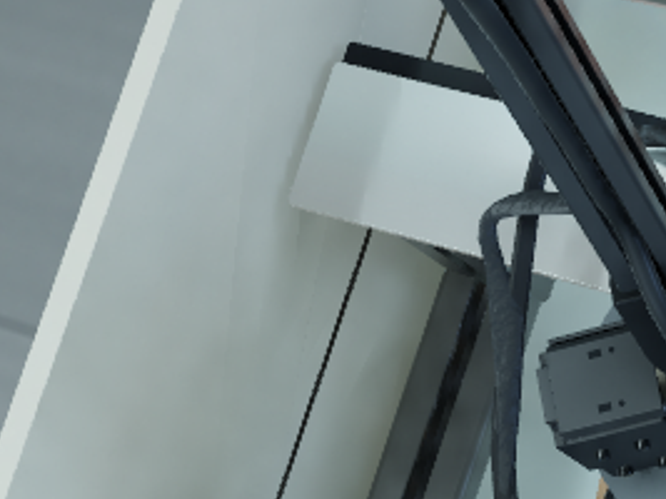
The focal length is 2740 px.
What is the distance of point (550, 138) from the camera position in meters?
0.673

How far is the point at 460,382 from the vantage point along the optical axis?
43.80 inches

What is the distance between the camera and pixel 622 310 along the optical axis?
730 mm

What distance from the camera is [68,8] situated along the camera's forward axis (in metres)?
2.186

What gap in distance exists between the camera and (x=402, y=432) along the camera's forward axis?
1.104 metres

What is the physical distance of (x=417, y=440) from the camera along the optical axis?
43.33 inches

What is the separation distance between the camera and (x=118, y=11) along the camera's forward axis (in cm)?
216.7
